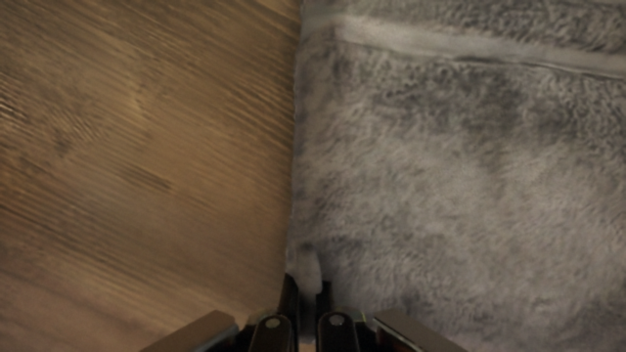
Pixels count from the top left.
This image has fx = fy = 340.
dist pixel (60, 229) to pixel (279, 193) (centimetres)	12.0
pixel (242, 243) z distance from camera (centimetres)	17.6
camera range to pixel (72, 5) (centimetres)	15.8
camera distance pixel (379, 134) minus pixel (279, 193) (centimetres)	-3.4
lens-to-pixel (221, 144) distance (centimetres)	16.6
